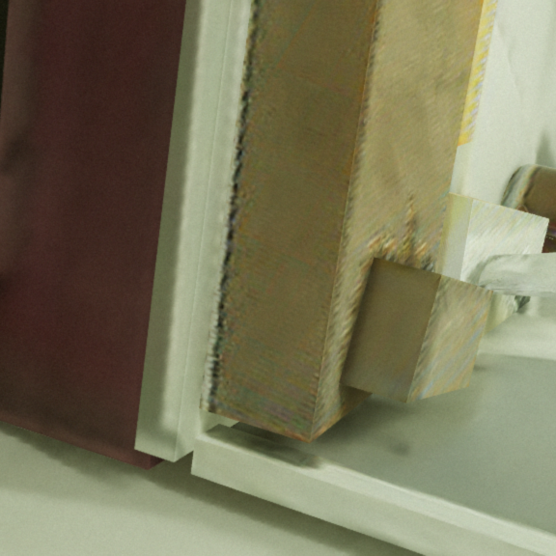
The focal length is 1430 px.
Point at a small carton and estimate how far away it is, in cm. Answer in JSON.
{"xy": [411, 354], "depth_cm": 87.7}
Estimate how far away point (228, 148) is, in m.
0.851
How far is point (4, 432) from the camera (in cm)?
98.4
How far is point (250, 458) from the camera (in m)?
0.891
